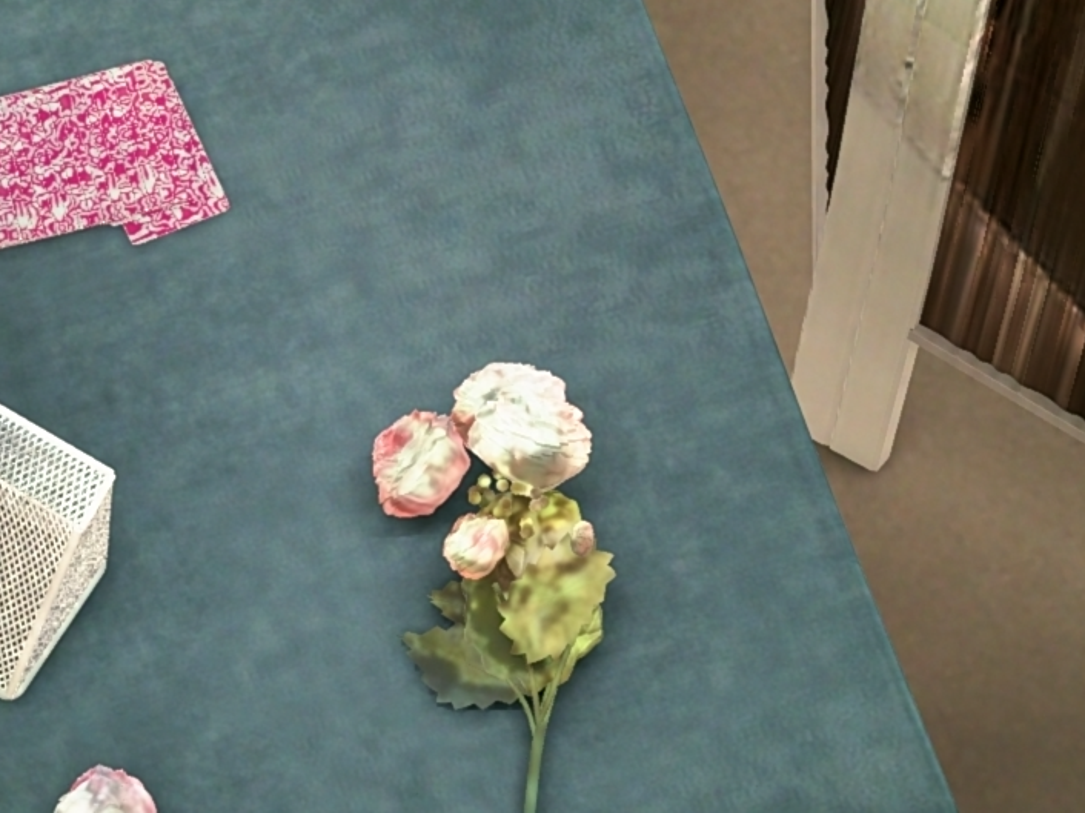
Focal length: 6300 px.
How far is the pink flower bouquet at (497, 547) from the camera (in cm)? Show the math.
Real size ~ 22.1 cm
Endpoints: (470, 375), (537, 790)
Apparent size = sqrt((537 - 470)**2 + (790 - 375)**2) = 420 px
Distance from the camera = focal length * real size / apparent size = 6300 * 22.1 / 420 = 331.5 cm
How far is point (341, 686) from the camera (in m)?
3.336
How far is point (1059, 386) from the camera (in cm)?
393.4
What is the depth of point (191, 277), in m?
3.429
